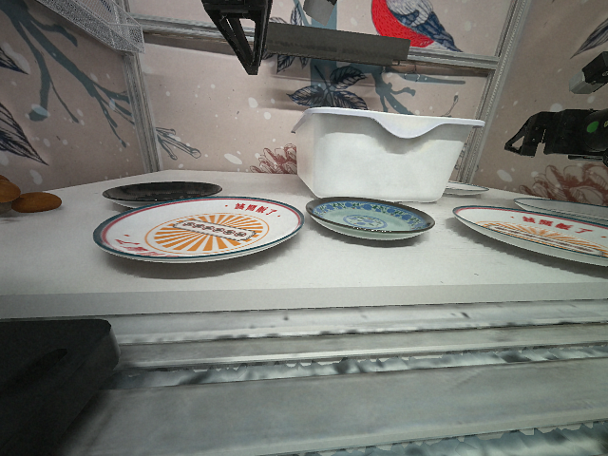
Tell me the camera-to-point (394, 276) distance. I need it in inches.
6.0
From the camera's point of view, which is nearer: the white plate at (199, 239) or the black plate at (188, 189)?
white plate
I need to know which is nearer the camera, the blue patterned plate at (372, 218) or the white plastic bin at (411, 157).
blue patterned plate
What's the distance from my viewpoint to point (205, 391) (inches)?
2.9
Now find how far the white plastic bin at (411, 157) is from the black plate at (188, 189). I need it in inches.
15.8
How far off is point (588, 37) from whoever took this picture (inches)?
19.8
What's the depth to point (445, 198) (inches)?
18.6
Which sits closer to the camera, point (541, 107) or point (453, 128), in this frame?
point (453, 128)
